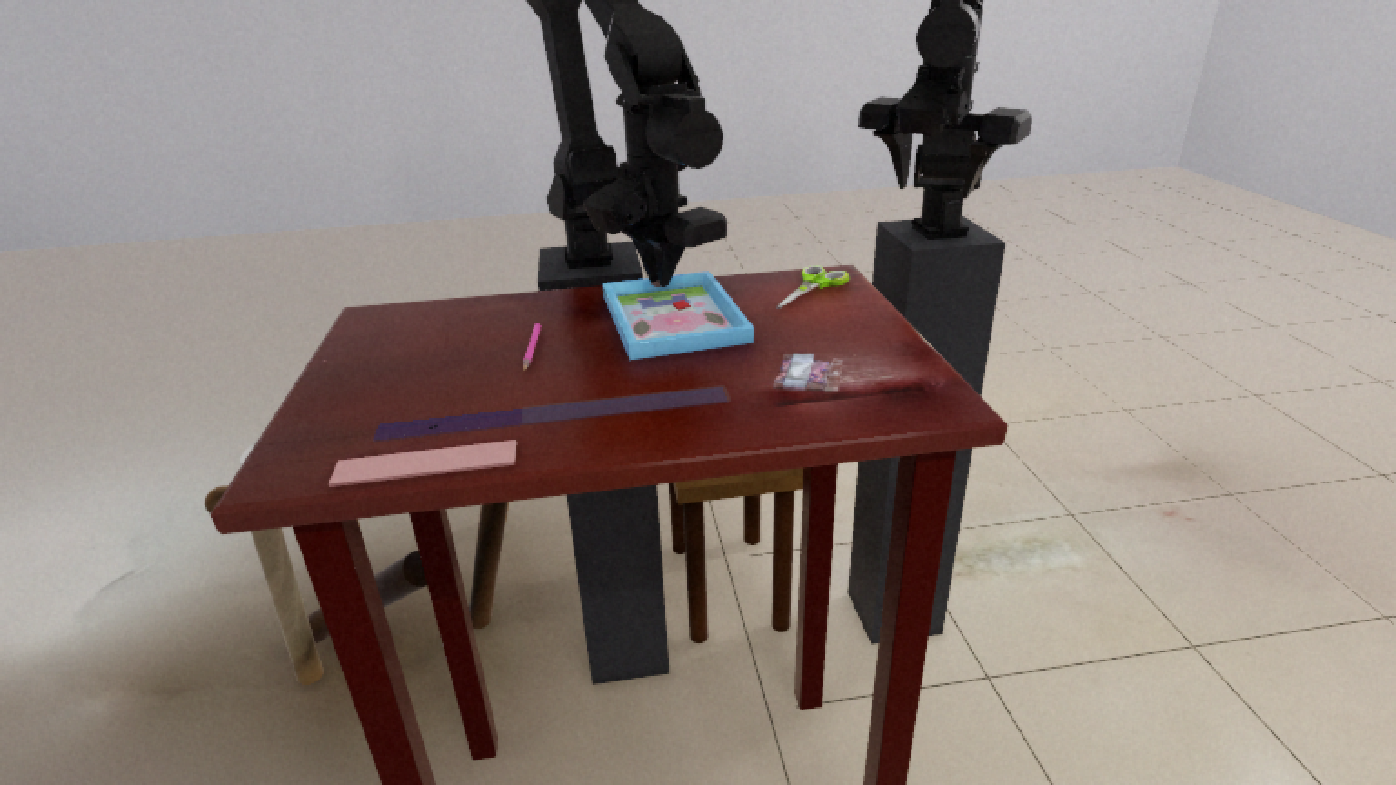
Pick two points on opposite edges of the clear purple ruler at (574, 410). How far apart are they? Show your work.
True size ≈ 32.4 cm
Edges: (376, 432), (728, 393)
Apparent size = √((728 − 376)² + (432 − 393)²) = 354 px
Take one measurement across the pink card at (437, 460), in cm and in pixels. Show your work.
True size ≈ 15.0 cm
Edges: (333, 473), (516, 451)
Apparent size = √((516 − 333)² + (473 − 451)²) = 184 px
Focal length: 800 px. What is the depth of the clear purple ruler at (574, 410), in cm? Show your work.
Depth = focal length × true size / apparent size = 800 × 32.4 / 354 = 73.2 cm
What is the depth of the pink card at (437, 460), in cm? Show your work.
Depth = focal length × true size / apparent size = 800 × 15.0 / 184 = 65.2 cm
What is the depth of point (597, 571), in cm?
130.5
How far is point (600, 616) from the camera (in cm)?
135.3
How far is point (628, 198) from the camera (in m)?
0.834
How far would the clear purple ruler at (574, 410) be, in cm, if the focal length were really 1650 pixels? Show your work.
Depth = focal length × true size / apparent size = 1650 × 32.4 / 354 = 151.0 cm
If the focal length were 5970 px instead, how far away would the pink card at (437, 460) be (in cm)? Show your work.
Depth = focal length × true size / apparent size = 5970 × 15.0 / 184 = 486.7 cm
